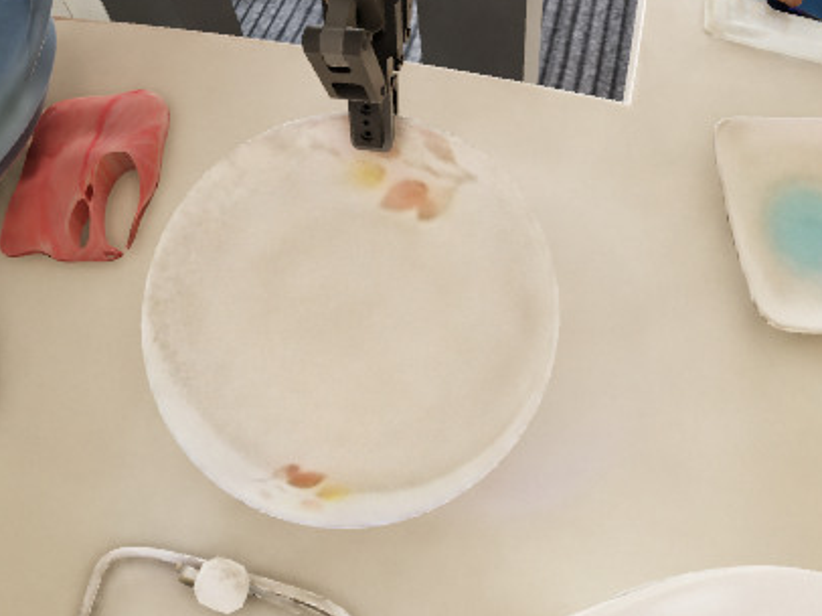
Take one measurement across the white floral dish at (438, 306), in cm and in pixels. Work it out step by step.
Actual size ≈ 21.0 cm
Opposite edges: (141, 320), (558, 320)
Size in the image = 558 - 141 = 417 px
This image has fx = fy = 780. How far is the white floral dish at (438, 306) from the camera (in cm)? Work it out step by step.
Distance from the camera = focal length * actual size / size in the image = 780 * 21.0 / 417 = 39.3 cm
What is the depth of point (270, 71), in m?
0.62
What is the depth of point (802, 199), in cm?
47.2
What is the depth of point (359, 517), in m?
0.35
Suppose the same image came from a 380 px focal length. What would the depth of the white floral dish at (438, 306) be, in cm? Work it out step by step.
Distance from the camera = focal length * actual size / size in the image = 380 * 21.0 / 417 = 19.1 cm
